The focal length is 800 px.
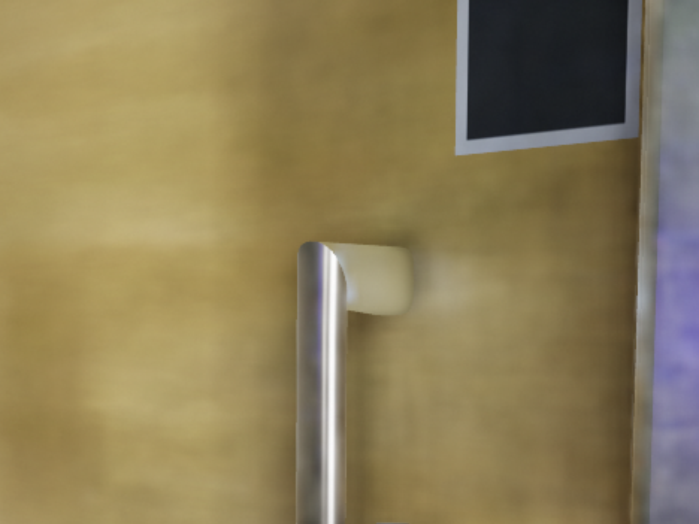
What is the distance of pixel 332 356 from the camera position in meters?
0.147

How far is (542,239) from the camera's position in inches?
6.54

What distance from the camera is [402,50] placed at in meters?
0.183

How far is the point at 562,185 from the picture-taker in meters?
0.165

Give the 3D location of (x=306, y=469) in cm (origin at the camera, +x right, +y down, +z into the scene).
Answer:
(-0.8, 3.9, 14.6)

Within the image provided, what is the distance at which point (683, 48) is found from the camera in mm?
129

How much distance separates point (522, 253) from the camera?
168 millimetres

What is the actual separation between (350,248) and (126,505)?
0.353 feet

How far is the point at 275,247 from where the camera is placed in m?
0.194

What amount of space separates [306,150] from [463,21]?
0.044 meters

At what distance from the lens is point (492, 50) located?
173mm

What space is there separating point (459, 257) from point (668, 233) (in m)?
0.052

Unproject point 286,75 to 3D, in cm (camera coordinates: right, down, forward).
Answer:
(-1.5, -4.3, 19.6)

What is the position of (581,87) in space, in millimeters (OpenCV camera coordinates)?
(45, -33, 165)

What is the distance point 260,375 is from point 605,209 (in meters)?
0.087

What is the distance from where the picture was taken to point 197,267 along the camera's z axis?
204 millimetres

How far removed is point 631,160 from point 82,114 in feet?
0.473
